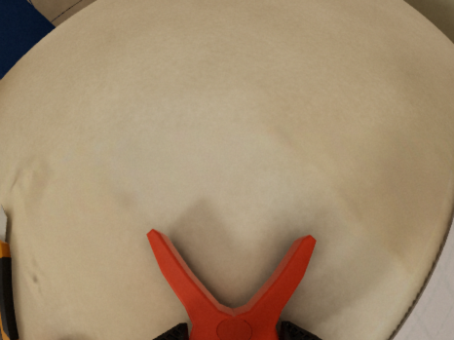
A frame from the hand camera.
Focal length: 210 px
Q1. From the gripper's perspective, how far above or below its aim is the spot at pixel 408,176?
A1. 9.8 cm up.

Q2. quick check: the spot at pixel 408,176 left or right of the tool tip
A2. Right.

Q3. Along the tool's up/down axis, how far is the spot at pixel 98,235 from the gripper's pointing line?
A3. 5.5 cm up.

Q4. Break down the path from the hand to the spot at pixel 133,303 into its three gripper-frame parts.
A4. 6.7 cm to the left; 1.2 cm up; 1.2 cm forward.

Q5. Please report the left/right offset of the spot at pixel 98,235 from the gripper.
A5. 9.6 cm to the left.

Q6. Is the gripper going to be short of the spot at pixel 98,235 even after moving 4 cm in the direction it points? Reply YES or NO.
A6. NO.

